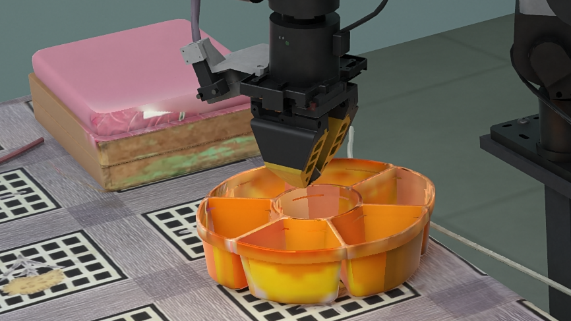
Measured from the camera, the farther of the orange divided tray @ [323, 246] and the spot at [208, 114] is the spot at [208, 114].
The depth of the wooden box @ [115, 151] is 1.72 metres.
The depth of the white cable @ [531, 273] is 1.61 metres.
From the lens, the spot at [123, 163] is about 1.72 metres away.
Straight-line distance, the white cable @ [531, 273] to the orange divided tray @ [323, 246]: 0.22 metres.
The distance between the lens and the spot at [208, 48] is 1.50 metres.
